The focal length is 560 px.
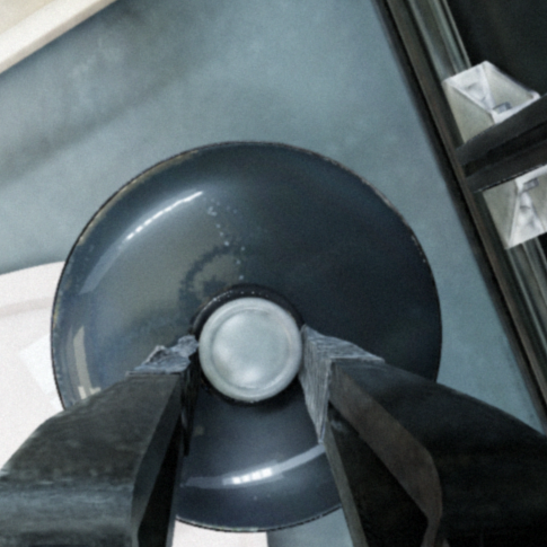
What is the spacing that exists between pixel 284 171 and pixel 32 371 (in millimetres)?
131

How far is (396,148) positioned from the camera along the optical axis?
0.27 meters

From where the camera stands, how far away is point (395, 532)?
0.11m

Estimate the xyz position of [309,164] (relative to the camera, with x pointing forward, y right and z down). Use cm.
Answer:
(16.2, 0.9, -2.9)

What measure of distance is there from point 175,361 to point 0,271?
168 mm

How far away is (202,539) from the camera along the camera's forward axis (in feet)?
0.83

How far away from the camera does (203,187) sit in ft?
0.51

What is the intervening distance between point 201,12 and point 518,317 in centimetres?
19.6

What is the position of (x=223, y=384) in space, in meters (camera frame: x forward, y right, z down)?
(0.137, -0.013, 0.028)

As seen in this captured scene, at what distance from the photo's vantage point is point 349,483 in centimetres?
11.4

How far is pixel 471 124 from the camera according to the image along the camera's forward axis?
0.25 m

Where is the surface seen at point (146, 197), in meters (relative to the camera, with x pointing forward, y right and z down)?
(0.155, -0.036, -0.020)

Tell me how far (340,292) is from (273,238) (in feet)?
0.08

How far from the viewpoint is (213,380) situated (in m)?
0.14

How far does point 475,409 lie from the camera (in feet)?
0.30

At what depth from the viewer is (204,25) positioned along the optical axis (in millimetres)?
266
